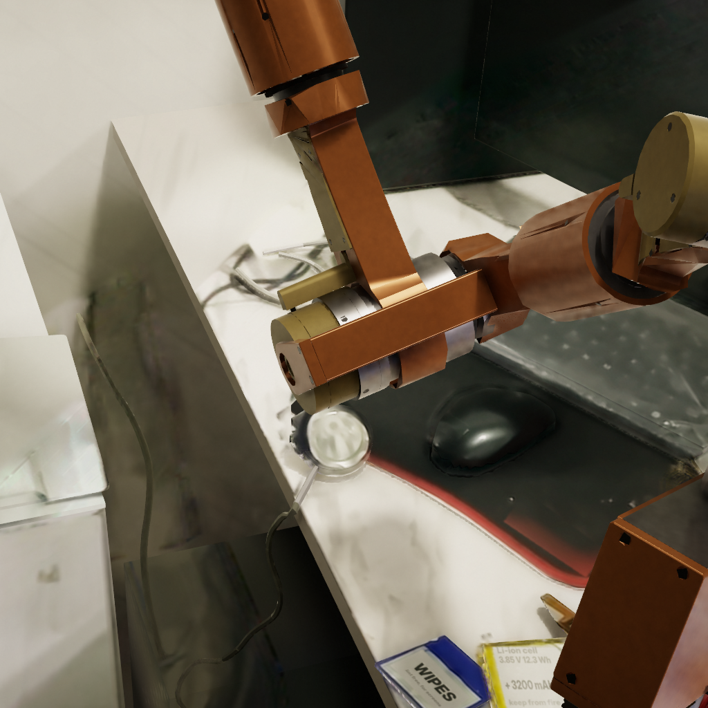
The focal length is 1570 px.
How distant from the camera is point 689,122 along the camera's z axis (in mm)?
580

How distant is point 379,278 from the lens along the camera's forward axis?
884 mm

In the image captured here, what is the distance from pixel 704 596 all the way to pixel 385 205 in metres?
0.353

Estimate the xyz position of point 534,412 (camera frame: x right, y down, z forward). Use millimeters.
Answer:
(131, 42, 1133)

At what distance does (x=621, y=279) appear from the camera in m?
0.721

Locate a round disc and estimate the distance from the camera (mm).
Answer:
(346,445), 1089 mm

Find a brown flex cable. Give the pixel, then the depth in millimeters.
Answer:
(559, 615), 977 millimeters

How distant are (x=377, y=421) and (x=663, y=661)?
544mm

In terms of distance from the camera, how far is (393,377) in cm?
89.8

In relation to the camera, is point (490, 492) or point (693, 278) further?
point (693, 278)

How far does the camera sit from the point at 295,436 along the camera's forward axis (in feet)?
3.575

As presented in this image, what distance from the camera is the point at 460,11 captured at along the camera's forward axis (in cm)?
133.6

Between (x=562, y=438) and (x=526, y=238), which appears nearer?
(x=526, y=238)

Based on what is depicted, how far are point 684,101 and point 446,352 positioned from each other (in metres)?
0.405

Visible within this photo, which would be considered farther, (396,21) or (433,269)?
(396,21)

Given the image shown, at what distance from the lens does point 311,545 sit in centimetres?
105.9

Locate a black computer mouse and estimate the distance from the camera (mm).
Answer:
(494, 412), 1125 mm

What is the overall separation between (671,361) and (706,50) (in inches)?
9.15

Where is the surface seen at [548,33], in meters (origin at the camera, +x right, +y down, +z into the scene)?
(0.157, -0.259, 1.265)

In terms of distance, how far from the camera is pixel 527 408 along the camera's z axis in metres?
1.135
